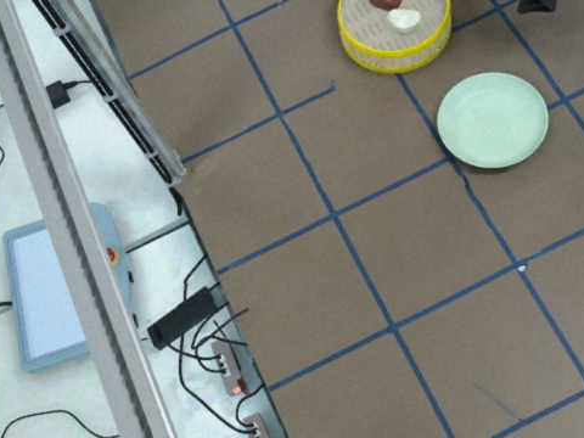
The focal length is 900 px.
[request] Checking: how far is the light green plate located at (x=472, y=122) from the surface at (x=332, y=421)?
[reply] The vector from the light green plate located at (x=472, y=122) to the surface at (x=332, y=421) has a length of 0.61 m.
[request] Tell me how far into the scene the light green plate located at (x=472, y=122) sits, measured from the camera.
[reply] Looking through the camera, the light green plate located at (x=472, y=122) is about 1.67 m away.
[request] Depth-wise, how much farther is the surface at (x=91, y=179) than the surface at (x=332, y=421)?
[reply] Seen from the camera, the surface at (x=91, y=179) lies further off than the surface at (x=332, y=421) by about 0.37 m.
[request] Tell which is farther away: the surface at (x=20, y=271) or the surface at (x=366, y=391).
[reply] Looking at the surface at (x=20, y=271) and the surface at (x=366, y=391), the one further back is the surface at (x=20, y=271).
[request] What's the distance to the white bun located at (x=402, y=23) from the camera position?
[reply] Relative to the camera, the white bun located at (x=402, y=23) sits at a depth of 1.72 m.
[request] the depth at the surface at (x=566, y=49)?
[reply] The surface at (x=566, y=49) has a depth from the camera of 1.70 m.
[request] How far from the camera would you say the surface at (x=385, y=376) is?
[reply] The range from the camera to the surface at (x=385, y=376) is 1.52 m.
